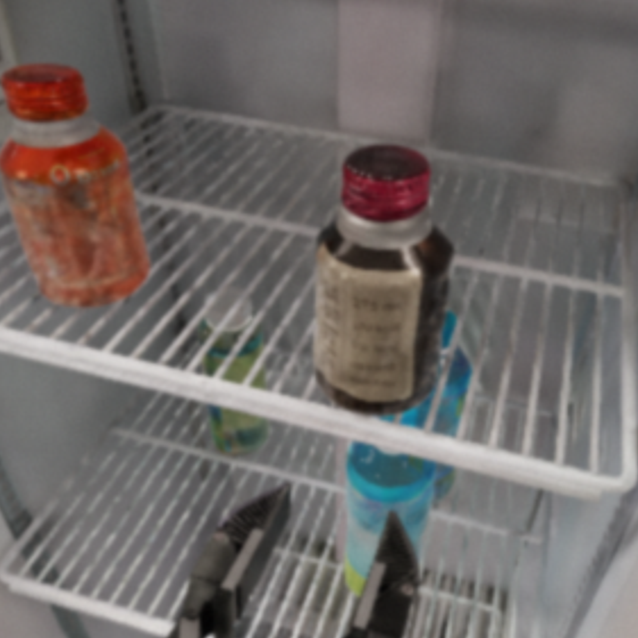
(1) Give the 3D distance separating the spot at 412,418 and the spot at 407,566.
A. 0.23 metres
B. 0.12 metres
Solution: B
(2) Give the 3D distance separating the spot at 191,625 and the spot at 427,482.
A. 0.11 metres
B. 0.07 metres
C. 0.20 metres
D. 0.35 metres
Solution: C
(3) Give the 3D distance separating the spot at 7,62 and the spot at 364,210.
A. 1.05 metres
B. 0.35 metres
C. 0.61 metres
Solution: B
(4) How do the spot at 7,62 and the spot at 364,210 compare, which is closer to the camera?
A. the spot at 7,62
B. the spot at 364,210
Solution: B
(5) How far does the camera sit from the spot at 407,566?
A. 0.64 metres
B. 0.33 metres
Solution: B
